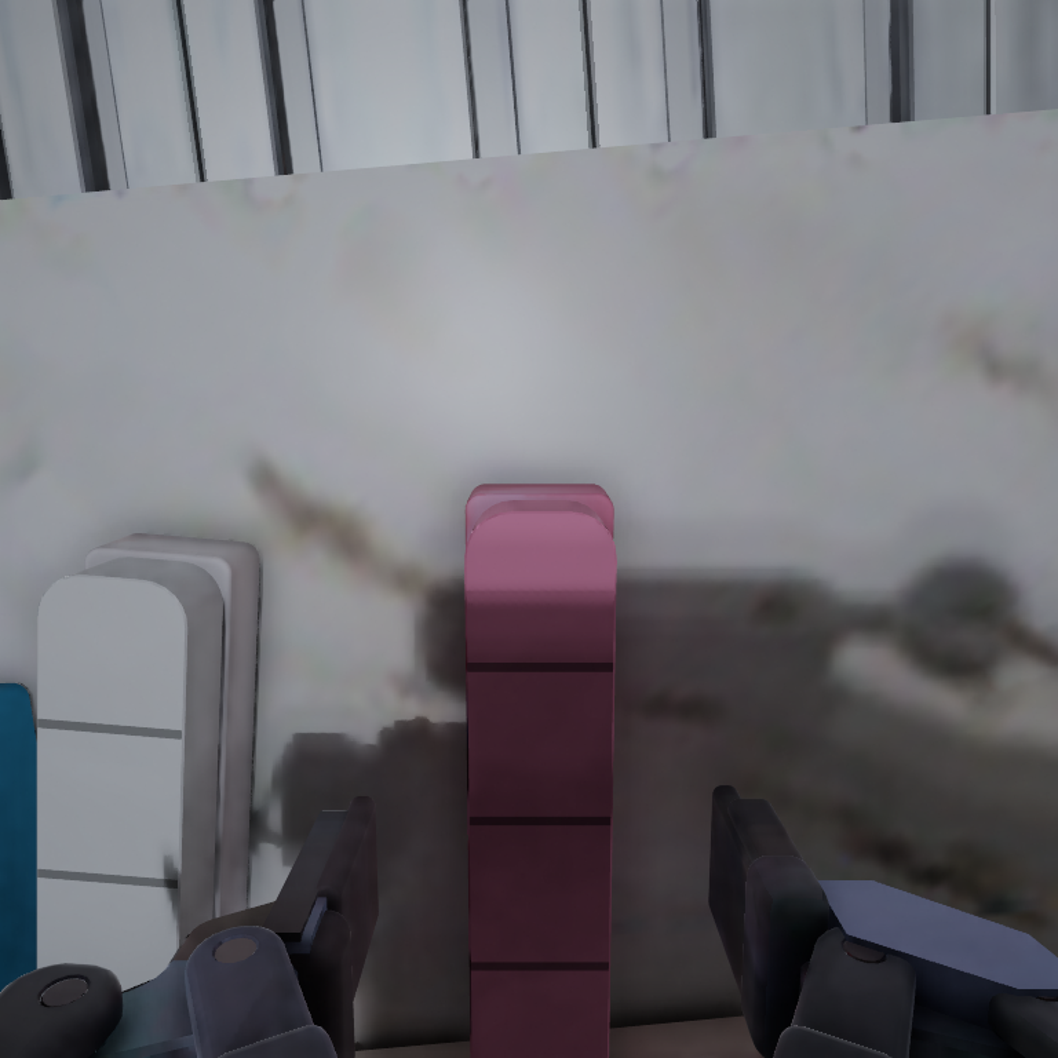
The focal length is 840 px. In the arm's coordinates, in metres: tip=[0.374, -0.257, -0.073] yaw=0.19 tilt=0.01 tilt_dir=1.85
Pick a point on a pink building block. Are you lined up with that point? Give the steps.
Pink building block: at (561, 621)
Going straight down, the gripper lands at: (542, 810)
Gap right in the picture ≈ 0.004 m
Gap up in the picture ≈ 0.039 m
Picture right, in the arm's axes = (cos(yaw), sin(yaw)) = (cos(0.19), sin(0.19)) = (0.982, 0.189)
Picture up, in the arm's axes = (-sin(yaw), cos(yaw)) = (-0.189, 0.982)
Move = gap right · picture right + gap up · picture up = 0.004 · (0.982, 0.189) + 0.039 · (-0.189, 0.982) = (-0.003, 0.039) m
New position = tip + move = (0.374, -0.257) + (-0.003, 0.039) = (0.371, -0.218) m
Distance to move = √((-0.003)² + 0.039²) = 0.039 m
Lined up (within 0.02 m)? 0.039 ≥ 0.02, so no
